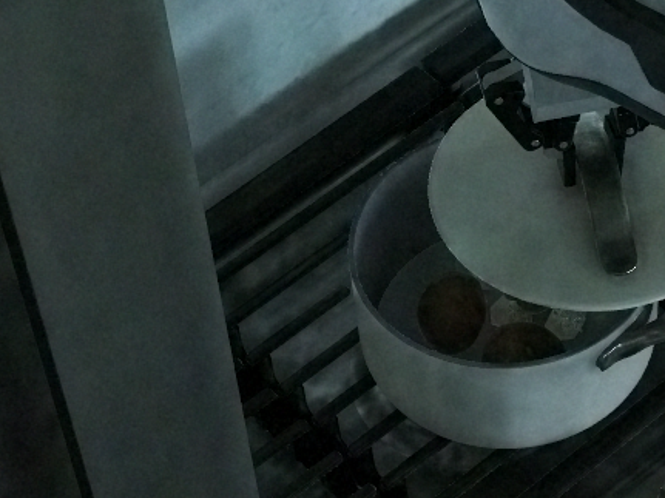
The distance between the lens and the stove cooktop at pixel (582, 460) is 1.60 m.
Seen from the camera, point (463, 321) lies at a depth of 1.61 m.
The photo places point (400, 79) at a depth of 1.82 m.
From the lens, point (114, 201) is about 0.77 m away.
The depth of point (505, 70) is 1.44 m.
Of point (102, 309) and point (516, 346), the one farther from the camera is point (516, 346).
In the real scene, the stove cooktop at pixel (582, 460) and point (463, 321) are separated by 0.12 m, point to point.
The z-distance from the camera to point (344, 474) is 1.63 m.
